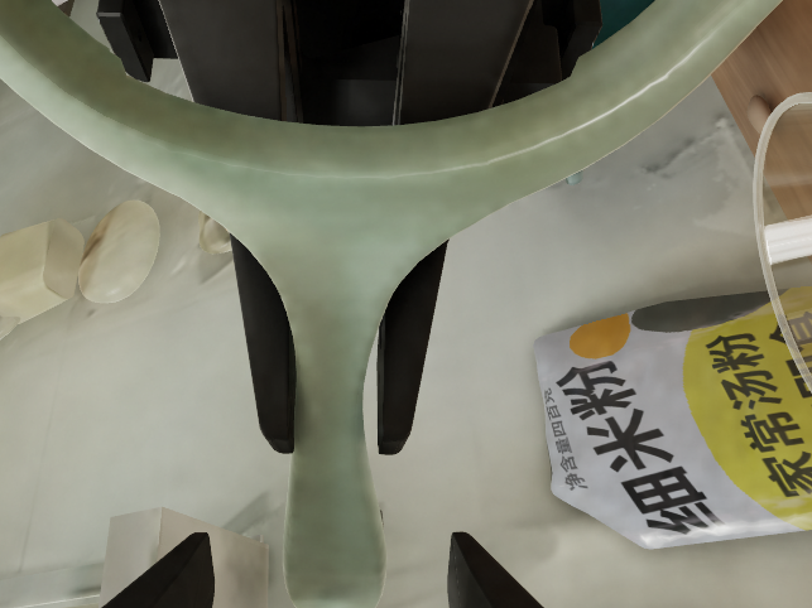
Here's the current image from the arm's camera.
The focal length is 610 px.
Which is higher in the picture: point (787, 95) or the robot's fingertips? point (787, 95)
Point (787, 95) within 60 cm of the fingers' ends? yes
